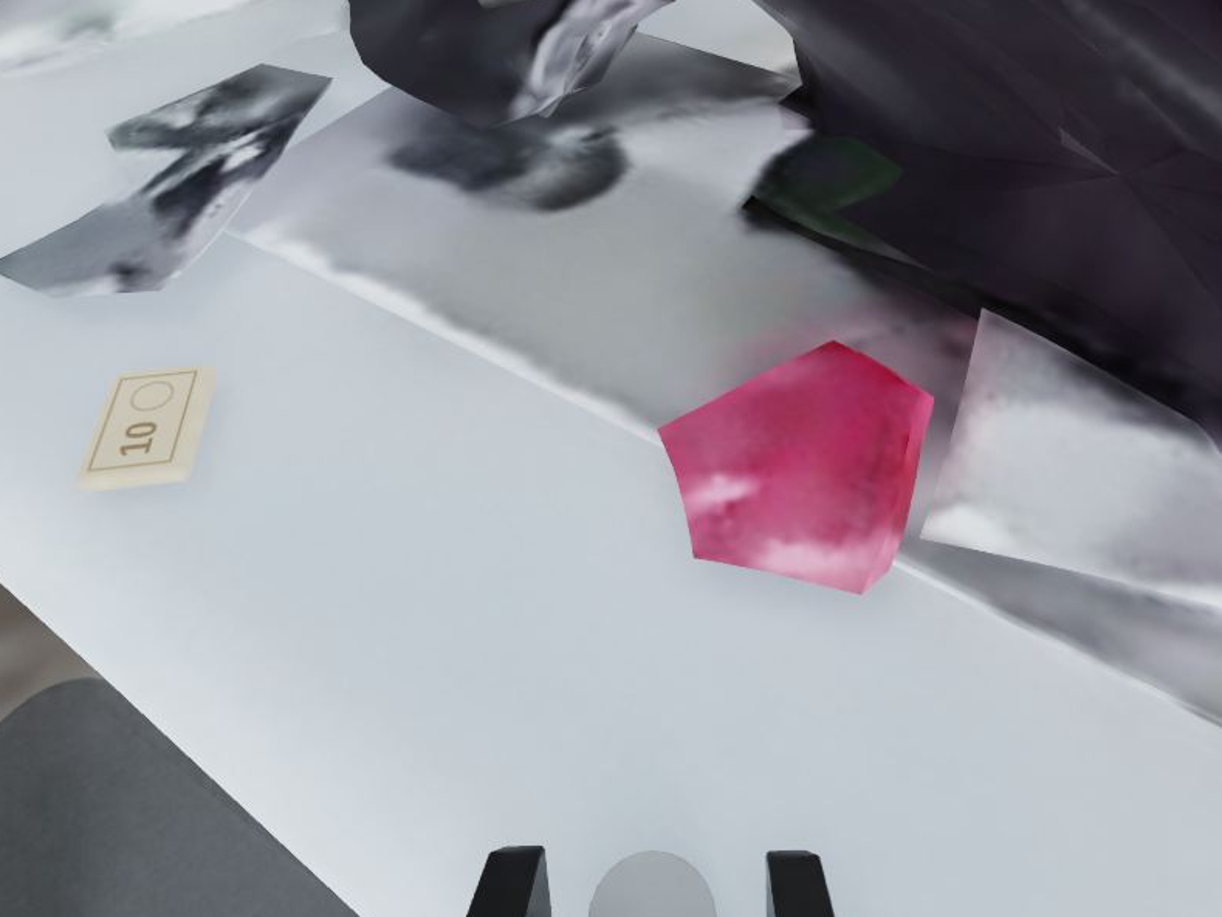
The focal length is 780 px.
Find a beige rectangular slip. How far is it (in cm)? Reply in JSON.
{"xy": [138, 425], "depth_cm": 19.9}
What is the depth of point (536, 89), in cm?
26.2
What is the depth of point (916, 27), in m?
0.179
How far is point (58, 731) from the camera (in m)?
0.632
